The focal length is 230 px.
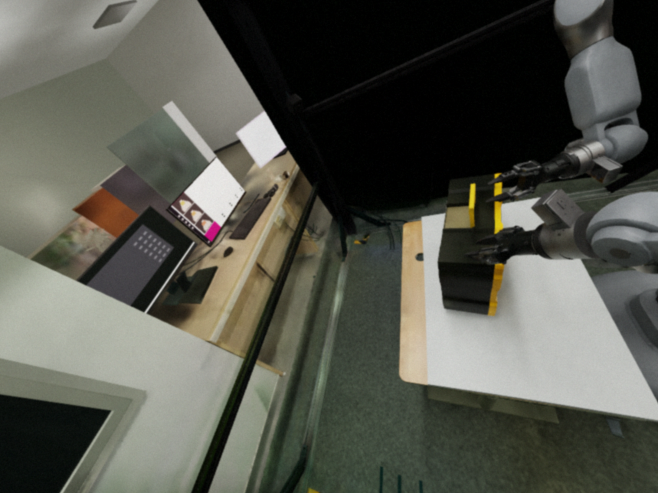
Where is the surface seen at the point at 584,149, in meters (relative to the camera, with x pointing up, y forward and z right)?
(0.237, 0.451, 0.766)

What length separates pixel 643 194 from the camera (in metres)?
0.215

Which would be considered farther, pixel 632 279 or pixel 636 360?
pixel 632 279

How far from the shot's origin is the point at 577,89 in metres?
0.470

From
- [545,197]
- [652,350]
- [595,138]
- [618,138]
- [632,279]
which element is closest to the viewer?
[545,197]

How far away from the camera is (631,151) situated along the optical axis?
0.409 meters

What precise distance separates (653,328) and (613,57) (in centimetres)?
92.7

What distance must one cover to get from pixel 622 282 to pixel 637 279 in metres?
0.050

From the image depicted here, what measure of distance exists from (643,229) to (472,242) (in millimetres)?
379

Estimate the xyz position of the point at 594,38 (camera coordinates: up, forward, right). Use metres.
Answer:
(0.486, 0.436, 0.745)

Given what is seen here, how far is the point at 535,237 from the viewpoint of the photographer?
1.087 feet

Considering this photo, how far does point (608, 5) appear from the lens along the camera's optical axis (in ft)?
1.351

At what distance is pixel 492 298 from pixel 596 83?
1.910 feet

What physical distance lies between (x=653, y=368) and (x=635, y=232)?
1018 mm

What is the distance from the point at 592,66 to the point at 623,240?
1.861 feet

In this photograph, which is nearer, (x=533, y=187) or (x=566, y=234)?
(x=566, y=234)

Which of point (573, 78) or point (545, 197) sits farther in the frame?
point (573, 78)

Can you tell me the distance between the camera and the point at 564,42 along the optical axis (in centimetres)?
48.1

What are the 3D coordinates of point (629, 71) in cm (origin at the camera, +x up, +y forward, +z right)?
(40.3, 41.0, 81.5)

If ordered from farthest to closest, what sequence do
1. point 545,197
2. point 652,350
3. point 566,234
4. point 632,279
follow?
point 632,279
point 652,350
point 545,197
point 566,234

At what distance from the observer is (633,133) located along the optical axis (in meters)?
0.405

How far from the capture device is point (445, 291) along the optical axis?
25.91 inches

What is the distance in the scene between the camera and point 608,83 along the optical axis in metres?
0.425
